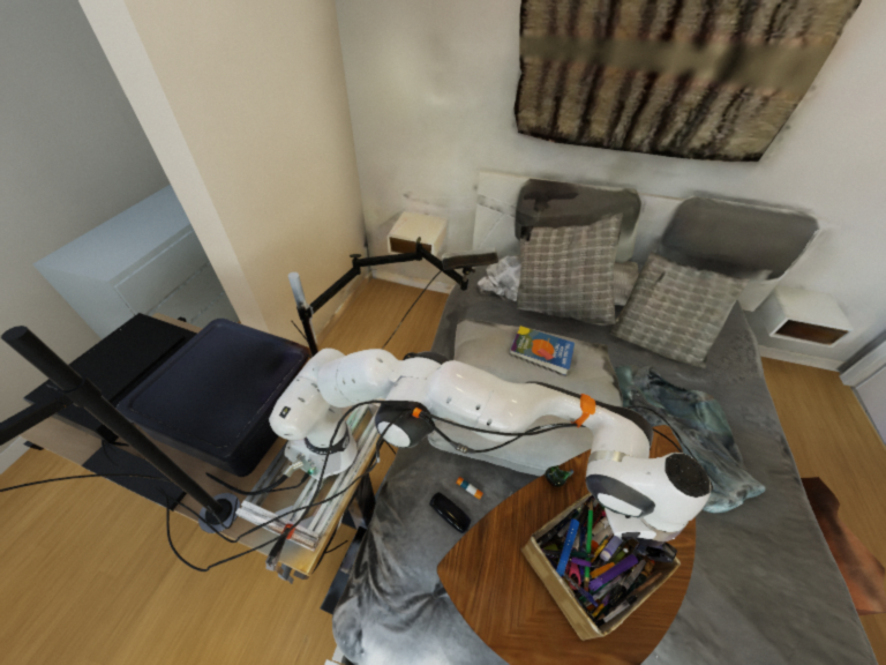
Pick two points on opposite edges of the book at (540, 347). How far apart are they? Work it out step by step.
Real span ≈ 23.6 cm
Opposite edges: (515, 337), (570, 359)
Span in pixels = √((570 - 515)² + (359 - 337)²) = 59 px
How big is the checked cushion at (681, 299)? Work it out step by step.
Real span ≈ 49.2 cm
Opposite edges: (655, 354), (698, 267)
Span in pixels = √((698 - 655)² + (354 - 267)²) = 97 px
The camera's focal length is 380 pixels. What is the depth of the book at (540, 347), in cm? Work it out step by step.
Depth = focal length × real span / span in pixels = 380 × 23.6 / 59 = 152.0 cm
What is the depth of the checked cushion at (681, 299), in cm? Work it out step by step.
Depth = focal length × real span / span in pixels = 380 × 49.2 / 97 = 192.7 cm
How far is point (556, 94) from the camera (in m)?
1.877
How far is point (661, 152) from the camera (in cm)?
193.7
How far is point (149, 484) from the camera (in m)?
1.134
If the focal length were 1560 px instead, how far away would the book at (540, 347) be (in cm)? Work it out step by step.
Depth = focal length × real span / span in pixels = 1560 × 23.6 / 59 = 624.0 cm
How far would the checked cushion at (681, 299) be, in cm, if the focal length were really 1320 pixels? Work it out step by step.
Depth = focal length × real span / span in pixels = 1320 × 49.2 / 97 = 669.5 cm
